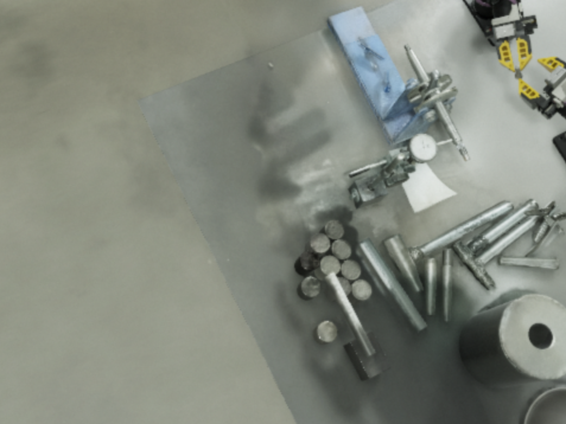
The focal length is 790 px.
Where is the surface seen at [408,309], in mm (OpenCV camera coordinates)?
(260, 203, 1680)

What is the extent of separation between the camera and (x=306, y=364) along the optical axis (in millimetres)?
1631

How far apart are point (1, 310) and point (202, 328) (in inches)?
15.65

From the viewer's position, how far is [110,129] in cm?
169.5

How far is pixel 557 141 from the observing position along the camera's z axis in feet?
6.19

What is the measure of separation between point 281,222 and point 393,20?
1.932 ft

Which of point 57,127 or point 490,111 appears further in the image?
point 490,111

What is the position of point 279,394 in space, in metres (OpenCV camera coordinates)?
(-0.008, 0.365, 1.604)

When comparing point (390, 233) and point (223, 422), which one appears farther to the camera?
point (390, 233)

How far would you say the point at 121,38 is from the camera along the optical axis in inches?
69.38

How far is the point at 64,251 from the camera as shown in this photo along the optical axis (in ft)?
5.25

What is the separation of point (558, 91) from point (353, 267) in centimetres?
52.8

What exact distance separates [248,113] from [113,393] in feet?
2.19

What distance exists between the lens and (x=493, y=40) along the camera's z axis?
193.7cm

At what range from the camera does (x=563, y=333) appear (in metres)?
1.54

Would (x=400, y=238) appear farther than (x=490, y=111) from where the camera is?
No

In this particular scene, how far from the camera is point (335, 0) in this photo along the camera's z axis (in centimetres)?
190.1

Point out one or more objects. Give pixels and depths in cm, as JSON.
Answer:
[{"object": "grey steel crankshaft", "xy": [436, 94], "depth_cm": 160.2}, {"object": "blue stand", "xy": [370, 58], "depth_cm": 183.1}, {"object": "big steel cylinder", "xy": [525, 354], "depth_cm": 151.6}]
